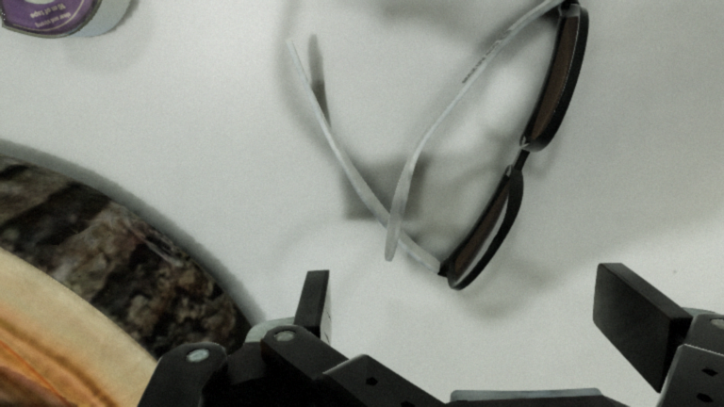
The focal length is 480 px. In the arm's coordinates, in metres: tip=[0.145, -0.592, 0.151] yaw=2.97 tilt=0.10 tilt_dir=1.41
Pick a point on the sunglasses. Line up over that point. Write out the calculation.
Sunglasses: at (507, 211)
Where the gripper would land: (425, 195)
Gap right in the image ≈ 0.028 m
Gap up in the image ≈ 0.009 m, ignoring height (the point only appears below the landing spot because of the viewpoint)
Image right, in the arm's axes = (cos(yaw), sin(yaw)) = (cos(2.97), sin(2.97)) = (-0.985, 0.171)
Image up, in the arm's axes = (-sin(yaw), cos(yaw)) = (-0.171, -0.985)
Move = gap right * image right + gap up * image up = 0.028 * (-0.985, 0.171) + 0.009 * (-0.171, -0.985) = (-0.029, -0.004) m
Target = tip + move = (0.145, -0.592) + (-0.029, -0.004) = (0.116, -0.596) m
Length of the move = sqrt((-0.029)^2 + (-0.004)^2) = 0.029 m
Lined up to begin with (within 0.02 m)? 0.029 >= 0.02, so no
